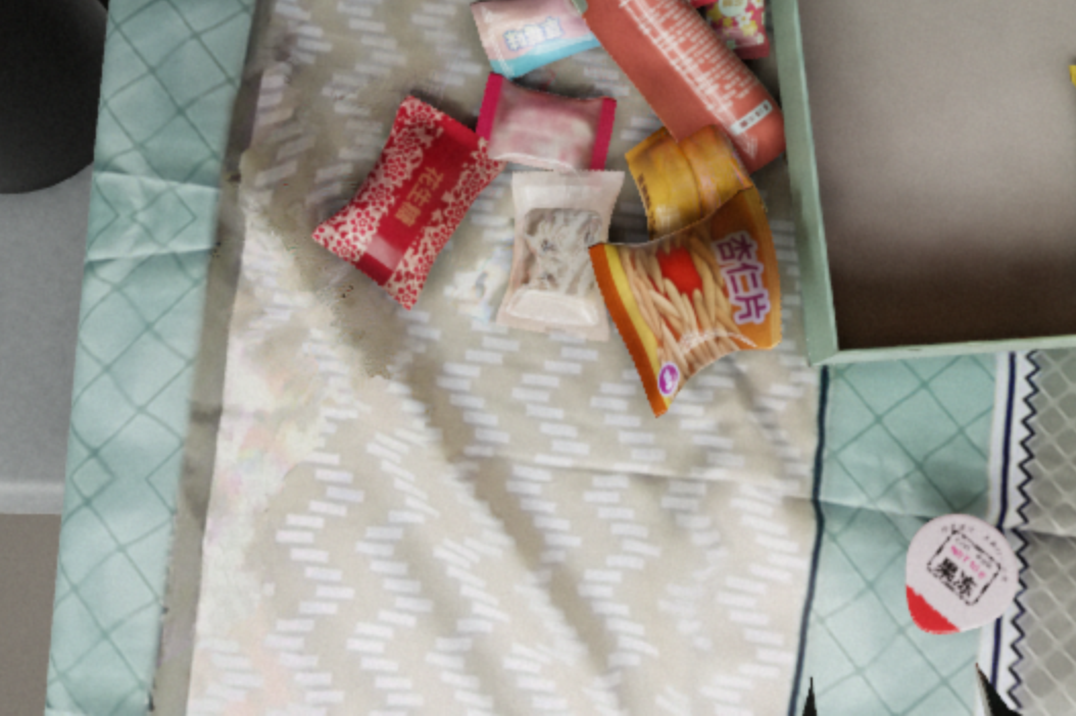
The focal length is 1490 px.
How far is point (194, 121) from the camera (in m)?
0.645
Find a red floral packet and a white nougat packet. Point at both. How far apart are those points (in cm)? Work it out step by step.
Red floral packet: at (448, 170), depth ≈ 63.3 cm
White nougat packet: at (558, 221), depth ≈ 63.2 cm
Offset in the image plane ≈ 5.2 cm
Depth offset = 63.3 - 63.2 = 0.1 cm
Straight-line distance = sqrt(offset in the image plane^2 + depth offset^2) = sqrt(5.2^2 + 0.1^2) = 5.2 cm
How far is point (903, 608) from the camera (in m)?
0.622
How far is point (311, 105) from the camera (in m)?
0.649
